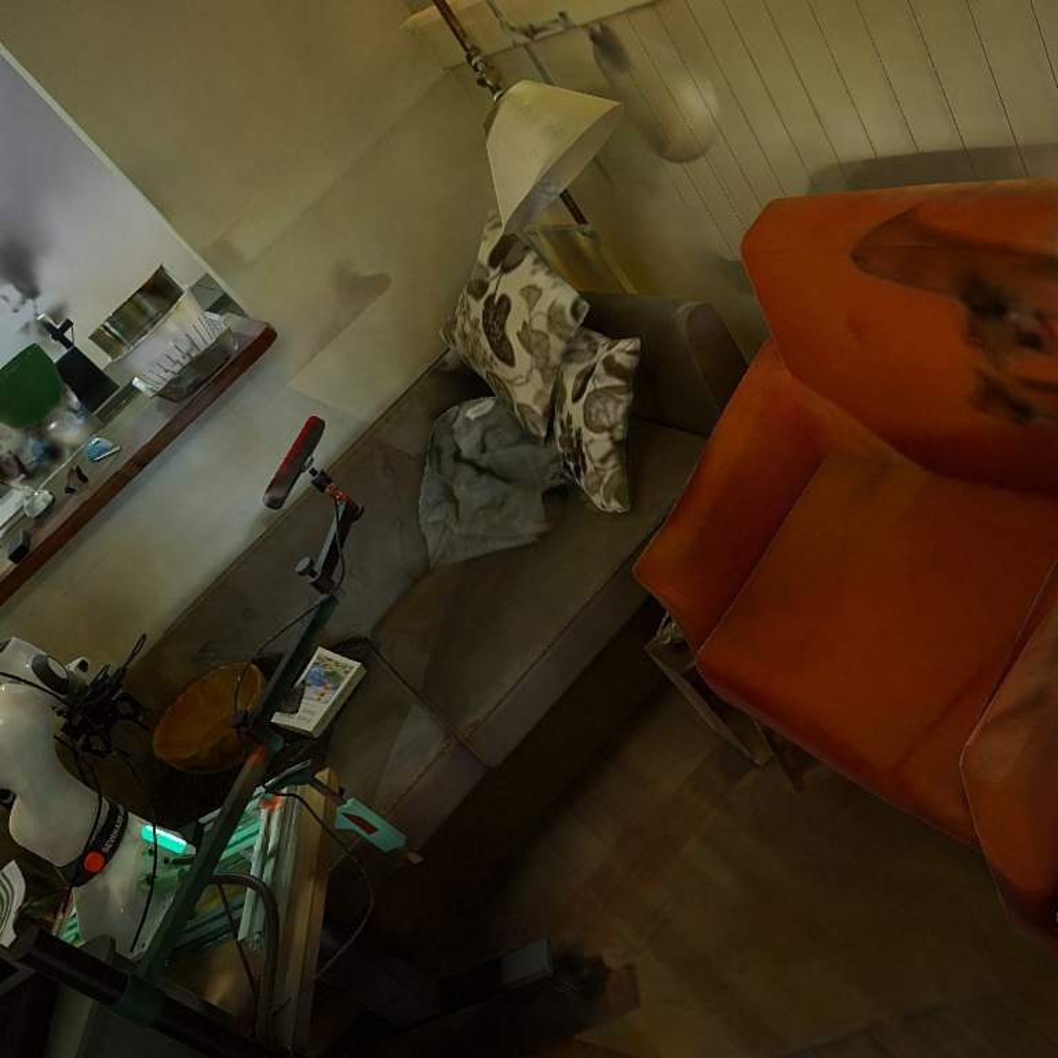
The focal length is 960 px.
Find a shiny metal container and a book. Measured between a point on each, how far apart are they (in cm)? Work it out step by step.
Shiny metal container: at (153, 291), depth: about 214.2 cm
Book: at (328, 674), depth: about 218.0 cm
Gap in the image plane: about 93.7 cm
Depth gap = 218.0 - 214.2 = 3.8 cm
Distance = sqrt(gap in the image plane^2 + depth gap^2) = sqrt(93.7^2 + 3.8^2) = 93.8 cm
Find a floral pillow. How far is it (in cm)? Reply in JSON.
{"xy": [521, 349], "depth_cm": 213.7}
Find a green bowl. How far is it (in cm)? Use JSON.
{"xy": [35, 387], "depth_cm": 273.1}
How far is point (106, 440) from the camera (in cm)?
236.2
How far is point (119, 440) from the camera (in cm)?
236.0
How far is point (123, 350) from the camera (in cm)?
216.7
